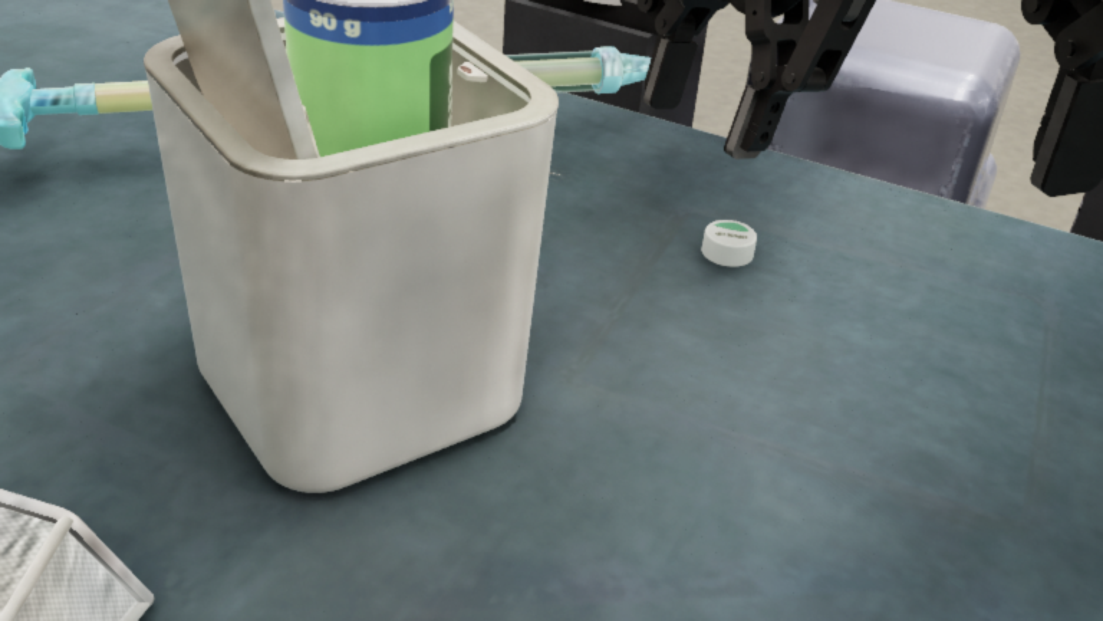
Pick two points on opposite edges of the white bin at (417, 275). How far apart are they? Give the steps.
Real size ≈ 15.5 cm
Opposite edges: (175, 233), (536, 275)
Apparent size = √((536 − 175)² + (275 − 233)²) = 363 px
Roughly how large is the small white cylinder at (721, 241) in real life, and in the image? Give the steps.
Real size ≈ 3.0 cm
Opposite edges: (703, 238), (755, 248)
Apparent size = √((755 − 703)² + (248 − 238)²) = 53 px
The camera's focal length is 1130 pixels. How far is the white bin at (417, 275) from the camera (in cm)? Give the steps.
Depth = focal length × real size ÷ apparent size = 1130 × 15.5 ÷ 363 = 48.3 cm
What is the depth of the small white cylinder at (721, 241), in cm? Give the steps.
Depth = focal length × real size ÷ apparent size = 1130 × 3.0 ÷ 53 = 64.0 cm
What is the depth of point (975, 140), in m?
0.918
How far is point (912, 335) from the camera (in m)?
0.618
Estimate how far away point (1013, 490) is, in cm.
52.2
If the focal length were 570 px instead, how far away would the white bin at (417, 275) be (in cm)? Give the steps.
Depth = focal length × real size ÷ apparent size = 570 × 15.5 ÷ 363 = 24.3 cm
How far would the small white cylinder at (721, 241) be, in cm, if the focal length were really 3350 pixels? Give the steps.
Depth = focal length × real size ÷ apparent size = 3350 × 3.0 ÷ 53 = 189.6 cm
